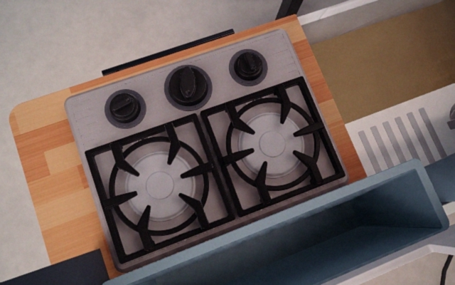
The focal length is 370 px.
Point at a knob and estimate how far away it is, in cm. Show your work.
Pixel: (188, 86)
Edges: (174, 73), (202, 101)
Size in pixels = √((202 - 174)² + (101 - 73)²) = 40 px
Real size ≈ 4.7 cm
Depth = focal length × real size / size in pixels = 370 × 4.7 / 40 = 43.5 cm
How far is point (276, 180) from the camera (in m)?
0.44
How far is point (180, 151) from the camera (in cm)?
43.6
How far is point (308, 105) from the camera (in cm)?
45.4
